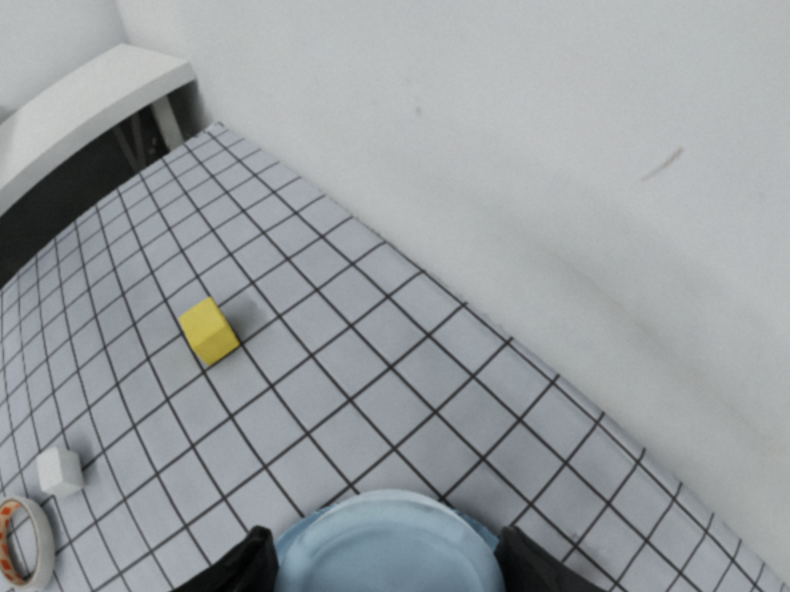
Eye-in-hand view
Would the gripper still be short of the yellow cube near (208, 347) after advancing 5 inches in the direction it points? Yes
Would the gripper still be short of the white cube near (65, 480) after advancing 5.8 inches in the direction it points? No
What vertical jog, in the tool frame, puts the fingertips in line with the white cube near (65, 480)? Go 2.8 inches down.
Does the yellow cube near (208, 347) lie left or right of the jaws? Left, judging by the image.
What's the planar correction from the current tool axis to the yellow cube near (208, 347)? You'd move 5.4 inches left and 1.2 inches up.
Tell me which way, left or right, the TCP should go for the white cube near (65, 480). left
